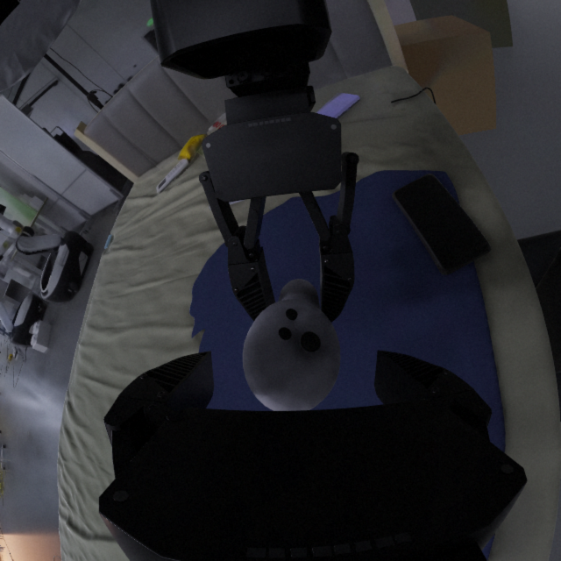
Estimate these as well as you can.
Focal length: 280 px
### Can you tell how far the lilac power bank seen at (344, 102) is from the camera in cm? A rough figure will do.
59 cm

### Quick one: the white remote control seen at (167, 181) or the black phone seen at (432, 226), which is farther out from the camera?
the white remote control

### Where along the depth axis is the white hand controller seen at (280, 341), counting from the camera in cm? A rough figure will do.
16 cm

### Checking: how far is the yellow snack packet seen at (188, 147) from my camera right now in cm? A rough figure will do.
84 cm

### What is the depth value of the surface at (252, 291) in cm? A rough figure will do.
20 cm

### is the surface at (295, 146) closer than 9 cm to the camera
no

### Need depth of the surface at (285, 490) from the camera. [cm] A rough figure will do.
4 cm

